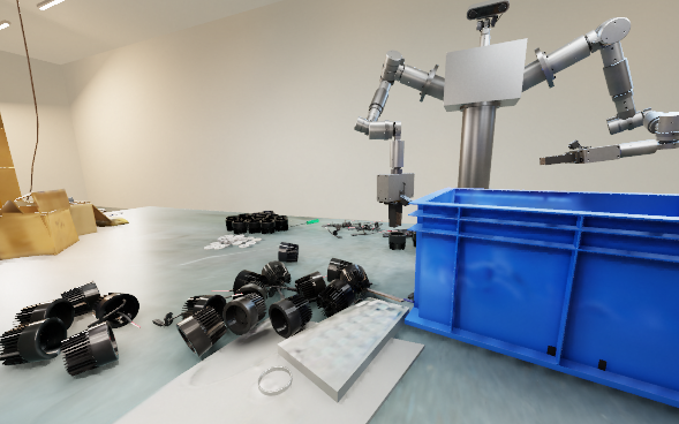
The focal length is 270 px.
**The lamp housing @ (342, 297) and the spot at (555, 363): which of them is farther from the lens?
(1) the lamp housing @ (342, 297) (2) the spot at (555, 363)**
(1)

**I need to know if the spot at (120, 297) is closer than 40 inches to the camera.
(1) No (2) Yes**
(2)

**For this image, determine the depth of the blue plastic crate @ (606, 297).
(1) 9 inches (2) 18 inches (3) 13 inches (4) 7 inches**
(3)

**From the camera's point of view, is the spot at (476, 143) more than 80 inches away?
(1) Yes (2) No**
(2)

